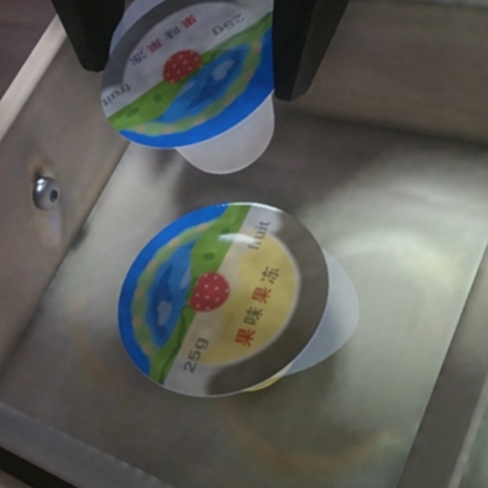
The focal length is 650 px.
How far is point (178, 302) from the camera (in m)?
0.15
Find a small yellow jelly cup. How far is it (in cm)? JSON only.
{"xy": [291, 296], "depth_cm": 14.0}
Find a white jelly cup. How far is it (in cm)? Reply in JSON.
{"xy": [178, 47], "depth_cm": 15.9}
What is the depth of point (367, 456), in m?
0.15
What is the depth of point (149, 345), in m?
0.14
